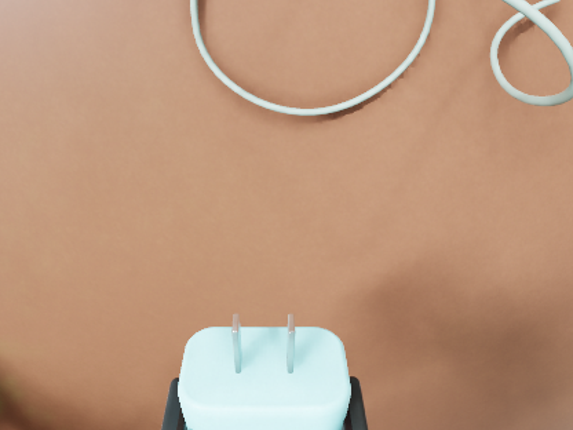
jaw tip to the white charger cable at (568, 51) distance: 0.127m
